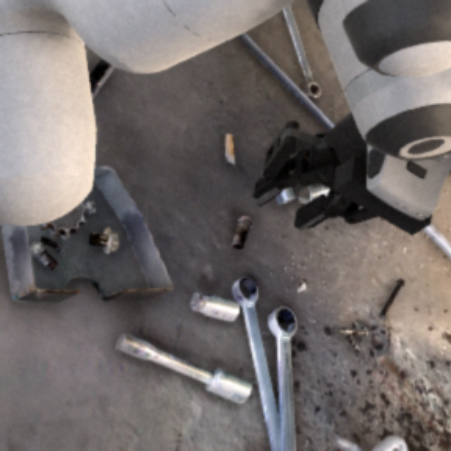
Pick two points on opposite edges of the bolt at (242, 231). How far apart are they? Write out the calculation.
True span ≈ 3.2 cm
Endpoints: (238, 248), (247, 216)
Apparent span = √((247 − 238)² + (248 − 216)²) = 33 px
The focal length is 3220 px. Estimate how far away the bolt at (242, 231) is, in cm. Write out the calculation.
Distance = focal length × true span / apparent span = 3220 × 3.2 / 33 = 312.2 cm
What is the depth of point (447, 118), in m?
2.667
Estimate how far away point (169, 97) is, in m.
2.985
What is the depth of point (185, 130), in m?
2.985
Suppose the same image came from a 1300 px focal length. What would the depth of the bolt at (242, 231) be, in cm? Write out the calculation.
Distance = focal length × true span / apparent span = 1300 × 3.2 / 33 = 126.1 cm
